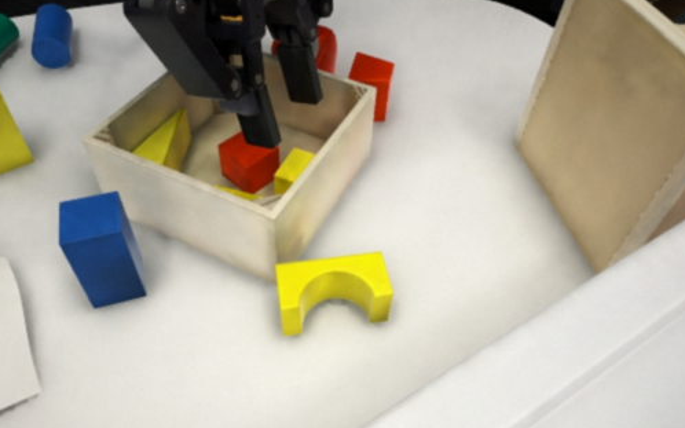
What's the distance between the blue cylinder seen at (47,47) and pixel (286,291)? A rough figure will do. 0.32 metres
Between the upright blue block seen at (114,264) and the blue cylinder seen at (47,47), which is nearer the lens? The upright blue block
Has pixel (323,406) got more than 0.4 metres of space between it and the camera? No
The yellow arch block seen at (345,274) — depth? A rough figure will do. 0.30 metres
From this vantage point, how far off is pixel (7,25)? A rough figure will do. 0.46 metres
Which is closer to where the photo was taken from, pixel (52,14) or pixel (286,291)? Pixel (286,291)
